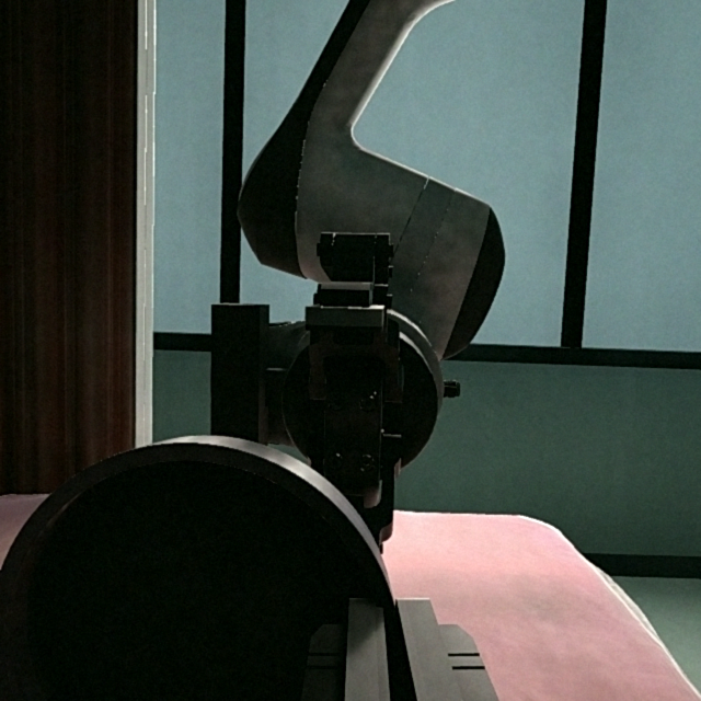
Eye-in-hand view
which nearer point [87, 432] vs point [71, 535]	point [71, 535]
depth of point [320, 87] (cm)	36.6
camera distance point [125, 160] minus point [329, 246] (cm)	70.7
point [490, 209] distance to camera (cm)	39.3
distance from camera to point [352, 319] (cm)	16.6
point [87, 432]–point [329, 246] distance (cm)	82.2
